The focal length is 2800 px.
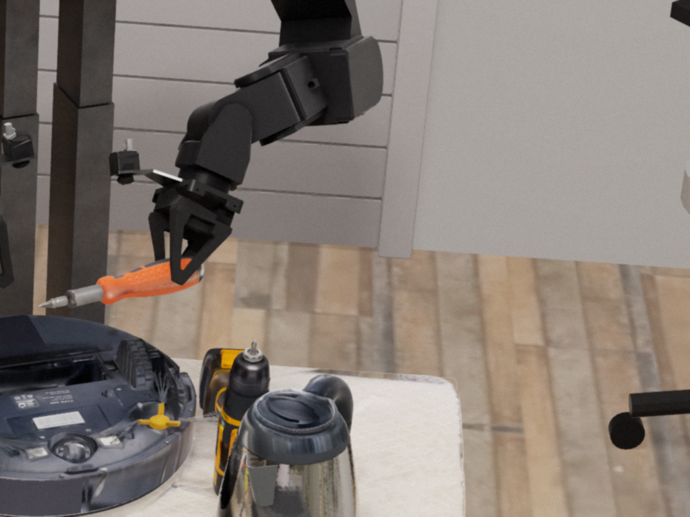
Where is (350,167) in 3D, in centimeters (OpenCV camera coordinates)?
(0.9, -15.9, 491.7)

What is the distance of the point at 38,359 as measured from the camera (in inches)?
119.45

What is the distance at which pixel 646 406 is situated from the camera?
443.9 centimetres

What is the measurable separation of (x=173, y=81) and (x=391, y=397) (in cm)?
178.7

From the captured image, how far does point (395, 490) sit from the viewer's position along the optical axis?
9.779 ft

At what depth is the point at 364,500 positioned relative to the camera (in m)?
2.959

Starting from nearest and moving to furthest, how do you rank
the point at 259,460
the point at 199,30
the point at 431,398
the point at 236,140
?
the point at 259,460, the point at 236,140, the point at 431,398, the point at 199,30

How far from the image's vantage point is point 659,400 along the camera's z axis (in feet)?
14.568

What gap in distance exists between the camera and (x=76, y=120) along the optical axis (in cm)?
325.2

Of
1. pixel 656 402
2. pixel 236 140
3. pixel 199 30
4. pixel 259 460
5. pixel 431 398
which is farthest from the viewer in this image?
pixel 199 30

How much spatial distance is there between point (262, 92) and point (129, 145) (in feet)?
0.519

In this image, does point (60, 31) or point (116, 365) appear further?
point (60, 31)

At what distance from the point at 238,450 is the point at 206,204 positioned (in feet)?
1.089

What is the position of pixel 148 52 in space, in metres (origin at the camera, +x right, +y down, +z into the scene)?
(-0.337, -0.353, 4.812)

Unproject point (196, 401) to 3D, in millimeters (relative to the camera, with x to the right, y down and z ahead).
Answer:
(-159, 153, 3003)

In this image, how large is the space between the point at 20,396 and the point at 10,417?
1.65 inches

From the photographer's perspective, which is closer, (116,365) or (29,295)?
(116,365)

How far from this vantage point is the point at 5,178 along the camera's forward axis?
3.237 meters

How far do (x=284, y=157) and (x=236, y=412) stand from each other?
2.062 m

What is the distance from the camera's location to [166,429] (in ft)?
9.675

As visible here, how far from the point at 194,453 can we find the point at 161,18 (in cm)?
188.0

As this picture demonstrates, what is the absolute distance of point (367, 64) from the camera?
10.514 feet

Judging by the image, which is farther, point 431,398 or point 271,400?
point 431,398
